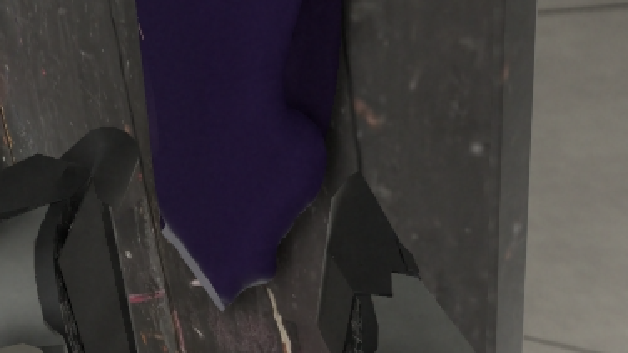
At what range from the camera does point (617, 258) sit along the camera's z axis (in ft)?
3.027

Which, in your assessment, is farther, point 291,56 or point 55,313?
point 291,56

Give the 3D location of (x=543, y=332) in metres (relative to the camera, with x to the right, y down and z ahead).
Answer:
(0.321, 0.223, 1.000)

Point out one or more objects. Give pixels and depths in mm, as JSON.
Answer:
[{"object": "dark purple fabric", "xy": [256, 59], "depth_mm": 212}]

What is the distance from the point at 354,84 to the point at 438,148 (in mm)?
32

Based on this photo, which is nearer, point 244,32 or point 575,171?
point 244,32

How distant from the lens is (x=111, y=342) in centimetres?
11.1

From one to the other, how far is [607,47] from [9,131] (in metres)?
0.748

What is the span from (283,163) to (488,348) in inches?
3.30

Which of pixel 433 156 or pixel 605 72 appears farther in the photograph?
pixel 605 72

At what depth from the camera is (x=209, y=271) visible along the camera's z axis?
252 mm

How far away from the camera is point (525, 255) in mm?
219

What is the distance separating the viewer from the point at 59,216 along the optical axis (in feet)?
0.286

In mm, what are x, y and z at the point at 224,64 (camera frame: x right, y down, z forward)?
(-29, -36, 217)

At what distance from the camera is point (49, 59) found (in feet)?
0.972

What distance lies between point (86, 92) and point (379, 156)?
0.475ft

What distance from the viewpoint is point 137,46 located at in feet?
0.855

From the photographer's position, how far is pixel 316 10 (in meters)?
0.204
